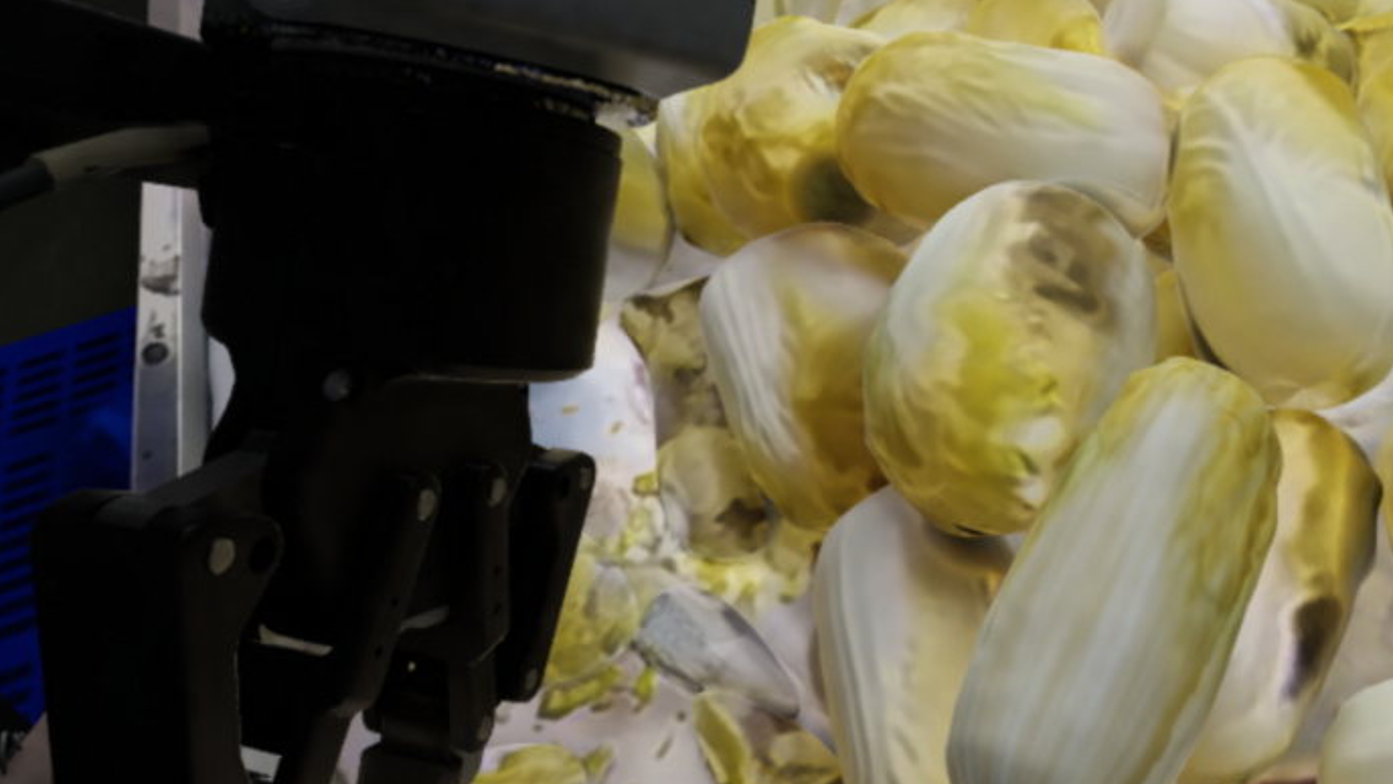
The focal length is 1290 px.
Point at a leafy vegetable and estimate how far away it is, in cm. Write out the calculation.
Location: (1304, 157)
Edges: (1230, 62), (1332, 406)
Apparent span = √((1332 - 1230)² + (406 - 62)²) = 359 px
Actual span ≈ 13.4 cm
Depth = focal length × actual span / apparent span = 1290 × 13.4 / 359 = 48.2 cm
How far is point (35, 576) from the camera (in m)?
0.195
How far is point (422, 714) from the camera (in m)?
0.280
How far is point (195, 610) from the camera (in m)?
0.193
